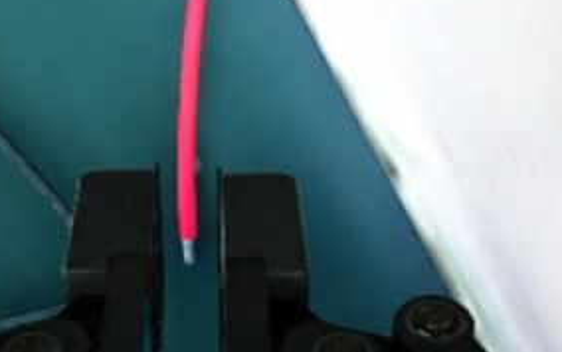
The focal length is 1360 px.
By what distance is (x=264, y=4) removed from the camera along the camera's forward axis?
18.1 centimetres

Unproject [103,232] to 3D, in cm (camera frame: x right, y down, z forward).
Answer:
(-1.8, 0.6, 13.7)

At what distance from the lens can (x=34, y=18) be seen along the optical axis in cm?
18.0

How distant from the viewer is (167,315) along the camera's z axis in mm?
188

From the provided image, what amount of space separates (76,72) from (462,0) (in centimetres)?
5.5

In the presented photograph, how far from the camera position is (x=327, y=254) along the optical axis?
0.188 meters

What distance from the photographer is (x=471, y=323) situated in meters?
0.129

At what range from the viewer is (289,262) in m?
0.135

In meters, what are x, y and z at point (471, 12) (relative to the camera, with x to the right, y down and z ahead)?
(0.027, -0.023, 0.192)

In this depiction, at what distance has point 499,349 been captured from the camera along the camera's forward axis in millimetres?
201

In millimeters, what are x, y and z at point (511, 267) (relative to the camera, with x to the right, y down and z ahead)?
(33, 13, 199)

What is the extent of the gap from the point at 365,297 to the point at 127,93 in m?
0.043

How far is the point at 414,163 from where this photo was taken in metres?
0.195

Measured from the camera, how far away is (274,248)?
137 mm
